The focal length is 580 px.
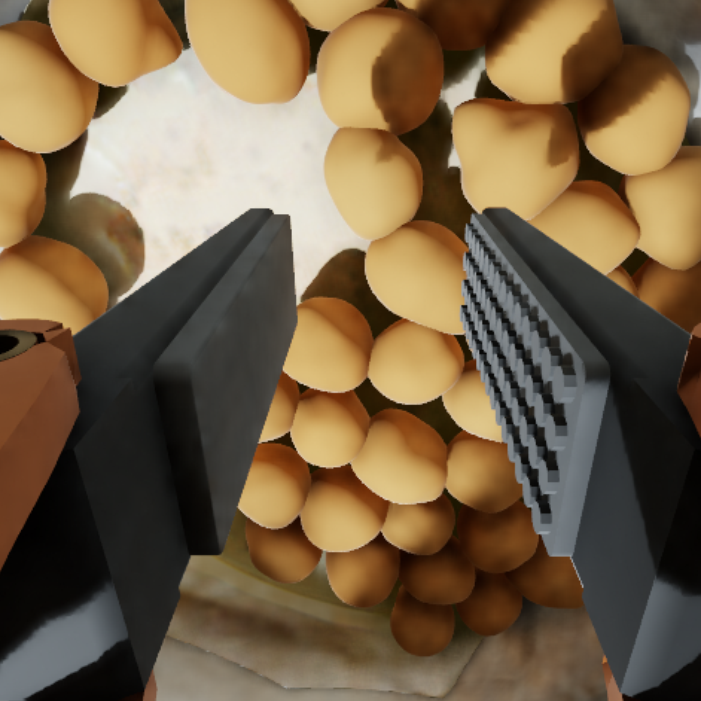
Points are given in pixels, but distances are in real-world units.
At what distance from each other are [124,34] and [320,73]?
0.142 feet

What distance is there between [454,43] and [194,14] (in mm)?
57

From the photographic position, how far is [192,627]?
0.225 metres

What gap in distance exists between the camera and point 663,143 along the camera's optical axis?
138 millimetres

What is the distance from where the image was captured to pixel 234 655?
0.730ft

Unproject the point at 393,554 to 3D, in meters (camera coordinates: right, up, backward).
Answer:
(0.015, -0.072, -0.199)

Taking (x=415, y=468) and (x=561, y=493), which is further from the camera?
(x=415, y=468)

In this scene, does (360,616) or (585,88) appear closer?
(585,88)

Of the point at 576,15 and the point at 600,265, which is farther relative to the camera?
the point at 600,265

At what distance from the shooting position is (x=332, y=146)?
147 millimetres

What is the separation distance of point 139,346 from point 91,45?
11.7 centimetres

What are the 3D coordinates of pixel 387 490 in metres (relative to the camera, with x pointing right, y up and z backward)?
(0.012, -0.043, -0.177)

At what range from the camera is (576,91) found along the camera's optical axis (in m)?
0.139

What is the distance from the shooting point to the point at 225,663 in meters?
0.219

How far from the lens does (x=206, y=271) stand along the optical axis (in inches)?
2.68

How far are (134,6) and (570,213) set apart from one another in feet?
0.357

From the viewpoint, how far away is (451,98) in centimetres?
15.8

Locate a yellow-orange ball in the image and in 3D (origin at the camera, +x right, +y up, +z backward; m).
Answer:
[381, 203], at (0.008, 0.035, -0.144)
